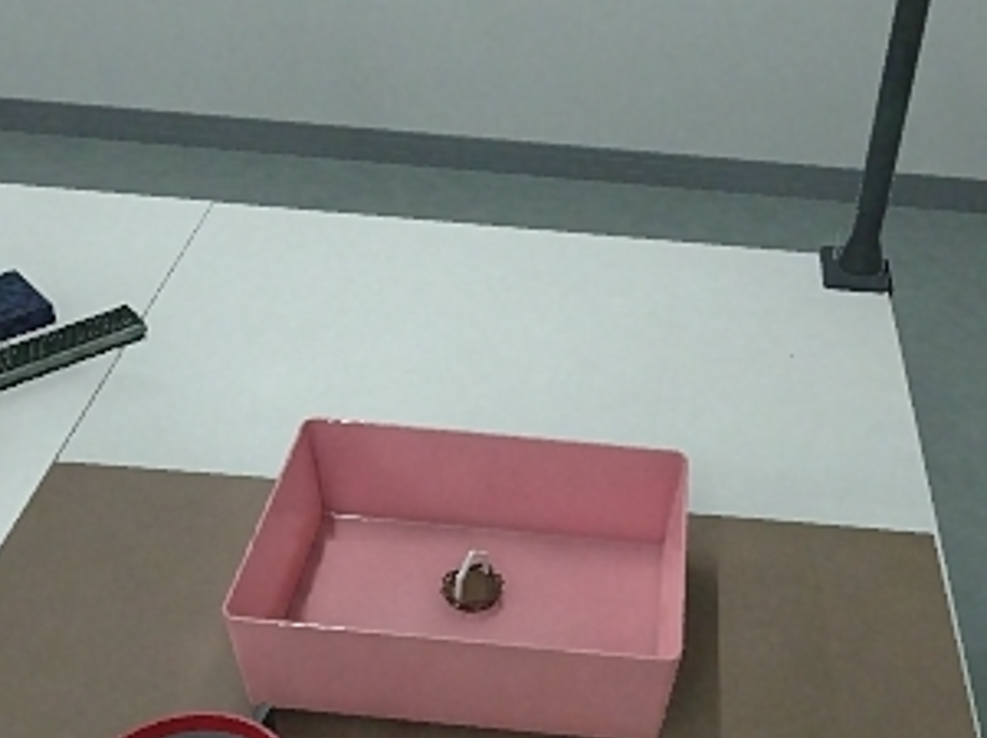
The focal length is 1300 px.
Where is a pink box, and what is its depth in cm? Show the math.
Pixel: (316, 555)
Endpoints: (246, 556), (685, 598)
Apparent size = √((685 − 246)² + (598 − 556)²) = 441 px
True size ≈ 33.1 cm
Depth = focal length × true size / apparent size = 1300 × 33.1 / 441 = 97.6 cm
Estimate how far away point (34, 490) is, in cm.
113.5
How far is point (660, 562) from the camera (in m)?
1.10
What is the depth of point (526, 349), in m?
1.35
